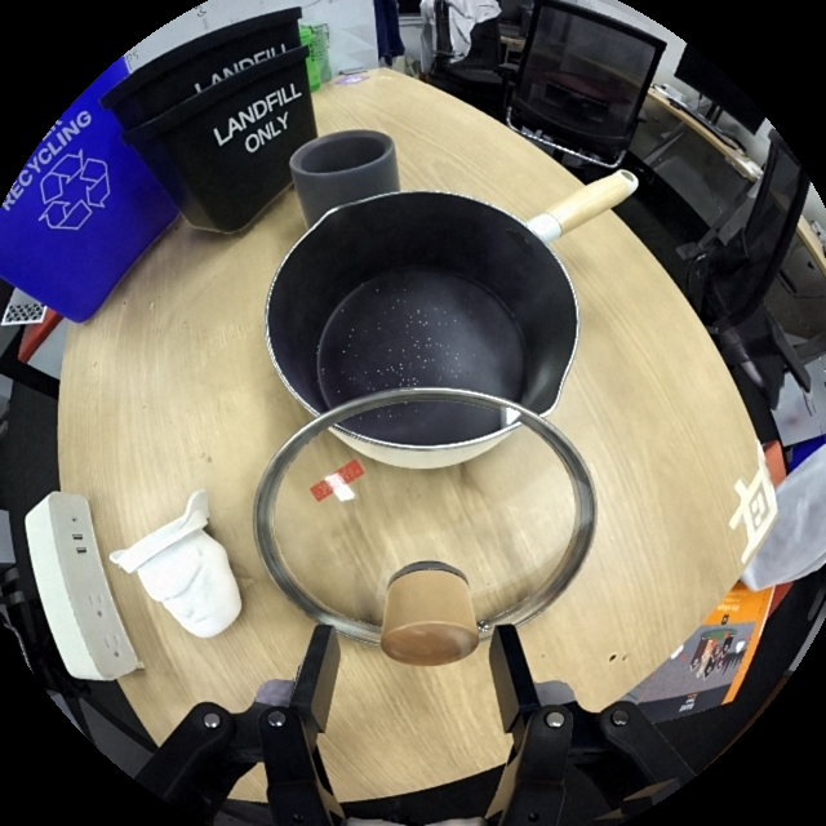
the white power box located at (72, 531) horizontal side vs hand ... Left
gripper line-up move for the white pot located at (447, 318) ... Right 24mm, then up 127mm
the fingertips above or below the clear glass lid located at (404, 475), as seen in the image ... Below
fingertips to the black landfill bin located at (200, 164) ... Left 179mm, then up 275mm, then forward 118mm
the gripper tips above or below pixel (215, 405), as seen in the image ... Below
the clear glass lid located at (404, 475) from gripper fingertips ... 62mm
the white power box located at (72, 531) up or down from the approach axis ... Down
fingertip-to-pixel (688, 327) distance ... 359mm
